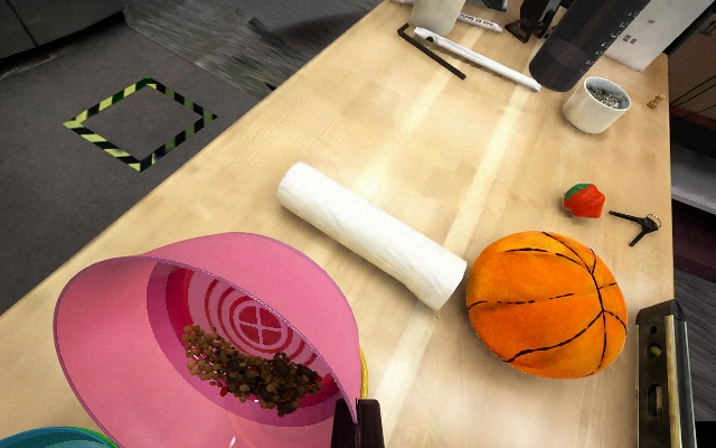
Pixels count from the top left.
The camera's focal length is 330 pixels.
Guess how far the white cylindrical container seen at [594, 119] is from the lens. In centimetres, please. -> 53 cm.
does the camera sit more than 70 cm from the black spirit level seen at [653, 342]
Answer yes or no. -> No.
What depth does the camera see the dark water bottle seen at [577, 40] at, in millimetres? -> 534 mm.
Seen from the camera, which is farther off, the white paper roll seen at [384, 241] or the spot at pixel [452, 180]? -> The spot at pixel [452, 180].
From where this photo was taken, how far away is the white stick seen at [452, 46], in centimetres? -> 59 cm.
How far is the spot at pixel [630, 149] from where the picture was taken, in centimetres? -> 56 cm.
